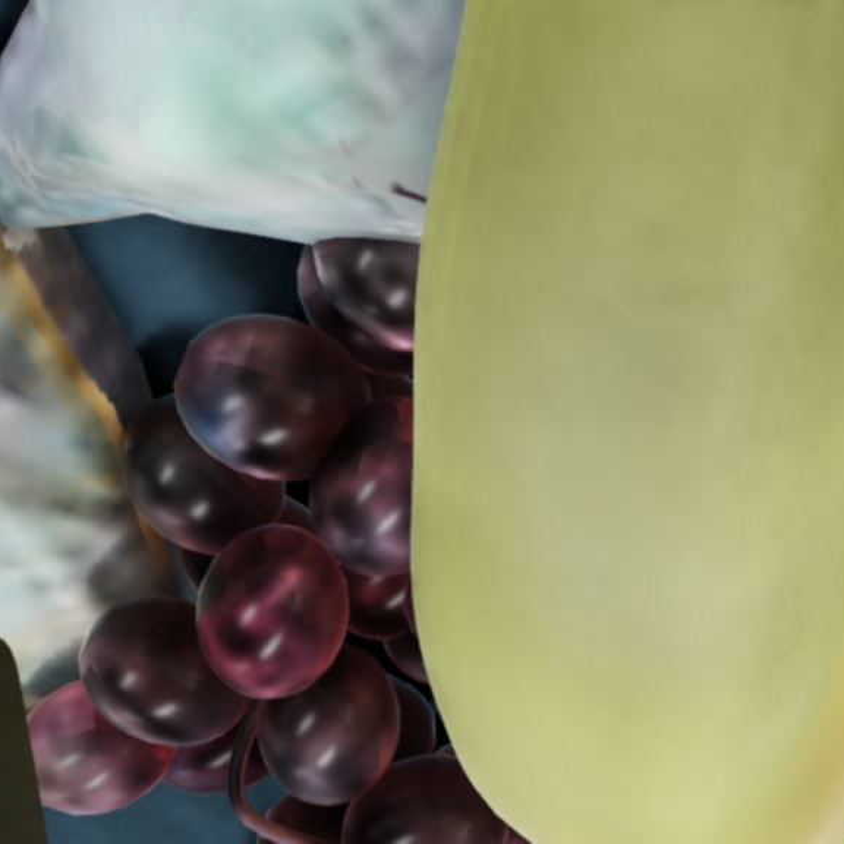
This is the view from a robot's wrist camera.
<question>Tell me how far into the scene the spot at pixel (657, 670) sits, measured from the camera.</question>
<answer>around 11.1 centimetres</answer>
